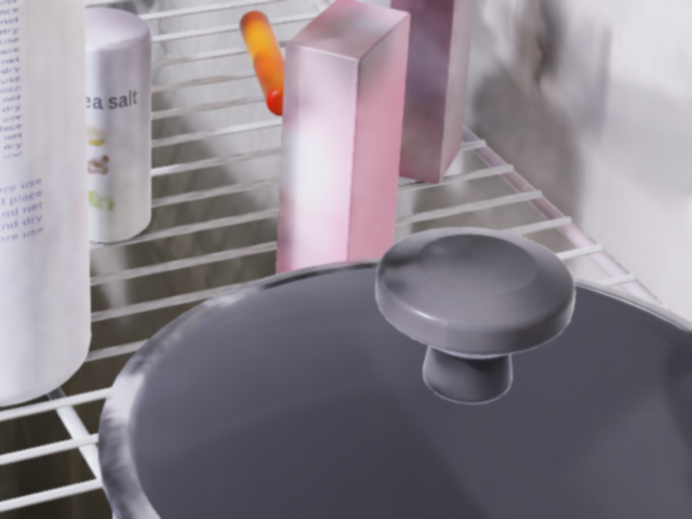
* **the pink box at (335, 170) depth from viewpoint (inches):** 30.7
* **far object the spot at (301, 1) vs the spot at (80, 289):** spot at (301, 1)
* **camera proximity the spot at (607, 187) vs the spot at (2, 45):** spot at (2, 45)
